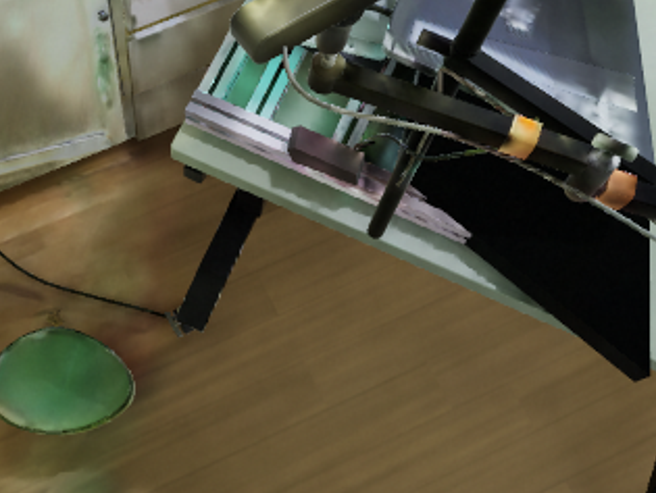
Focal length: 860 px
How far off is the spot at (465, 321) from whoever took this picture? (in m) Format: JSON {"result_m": 2.15}
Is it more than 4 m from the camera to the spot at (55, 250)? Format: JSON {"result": false}
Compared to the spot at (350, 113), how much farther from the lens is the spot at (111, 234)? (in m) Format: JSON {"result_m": 1.46}
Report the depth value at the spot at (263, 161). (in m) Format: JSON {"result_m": 1.23}
